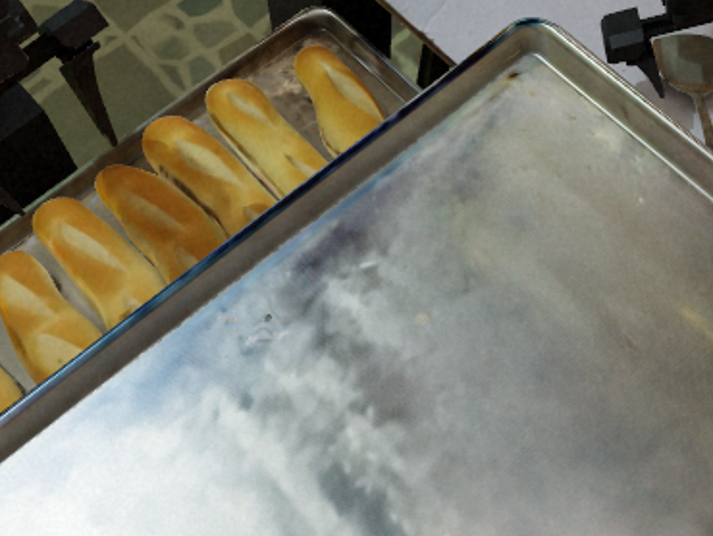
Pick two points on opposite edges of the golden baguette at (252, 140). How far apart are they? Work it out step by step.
Real size: about 6.3 cm
Opposite edges: (238, 154), (279, 115)
Apparent size = sqrt((279 - 238)^2 + (154 - 115)^2) = 57 px
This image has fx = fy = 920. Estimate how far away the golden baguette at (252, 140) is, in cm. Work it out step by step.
Depth = focal length * real size / apparent size = 920 * 6.3 / 57 = 101.7 cm
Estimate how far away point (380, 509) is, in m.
0.639
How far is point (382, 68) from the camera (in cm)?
109.2
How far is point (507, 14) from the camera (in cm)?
112.4
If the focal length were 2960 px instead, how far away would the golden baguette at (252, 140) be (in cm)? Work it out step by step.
Depth = focal length * real size / apparent size = 2960 * 6.3 / 57 = 327.2 cm
